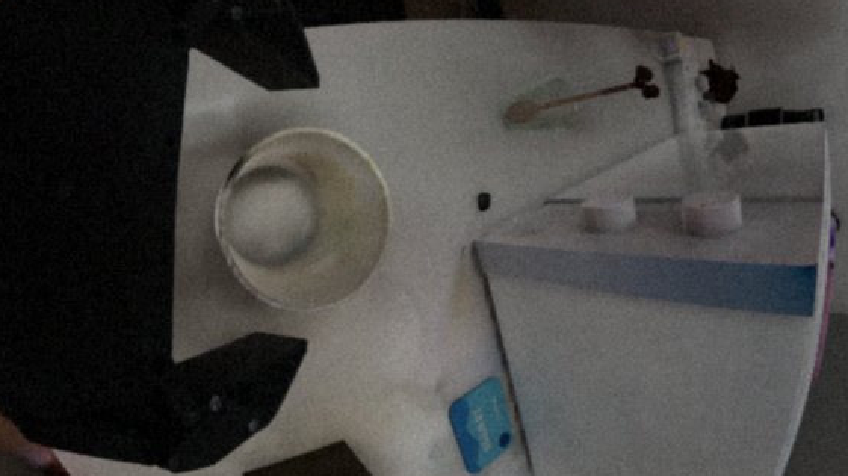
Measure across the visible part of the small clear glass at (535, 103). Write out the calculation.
True size: about 4.2 cm
Edges: (534, 83), (537, 134)
Apparent size = sqrt((537 - 534)^2 + (134 - 83)^2) = 51 px
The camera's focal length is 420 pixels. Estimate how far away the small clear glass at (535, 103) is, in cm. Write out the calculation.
Distance = focal length * true size / apparent size = 420 * 4.2 / 51 = 34.6 cm
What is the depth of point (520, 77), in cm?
38.4
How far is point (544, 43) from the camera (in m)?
0.409
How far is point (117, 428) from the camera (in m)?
0.065
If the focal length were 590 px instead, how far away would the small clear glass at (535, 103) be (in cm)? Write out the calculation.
Distance = focal length * true size / apparent size = 590 * 4.2 / 51 = 48.6 cm
